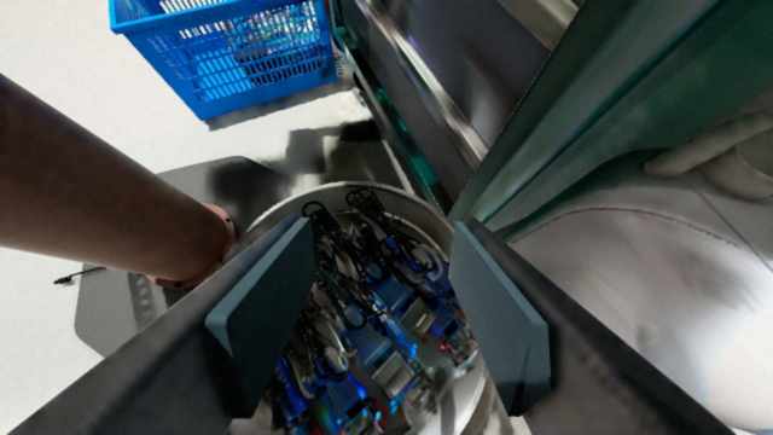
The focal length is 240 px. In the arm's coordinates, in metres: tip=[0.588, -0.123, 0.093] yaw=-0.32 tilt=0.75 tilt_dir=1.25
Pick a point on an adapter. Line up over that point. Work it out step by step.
Adapter: pixel (400, 293)
Where the gripper would land: (381, 298)
Error right in the image ≈ 0.019 m
Error up in the image ≈ 0.005 m
Image right, in the arm's axes = (cos(yaw), sin(yaw)) = (cos(-0.32), sin(-0.32)) = (0.949, -0.315)
Image up, in the arm's axes = (-sin(yaw), cos(yaw)) = (0.315, 0.949)
Move = error right * image right + error up * image up = 0.019 * (0.949, -0.315) + 0.005 * (0.315, 0.949) = (0.020, -0.001) m
Target = tip + move = (0.588, -0.123) + (0.020, -0.001) = (0.608, -0.124) m
Distance to move = sqrt(0.020^2 + (-0.001)^2) = 0.02002 m
Lined up already (within 0.02 m)? 0.02002 >= 0.02, so no
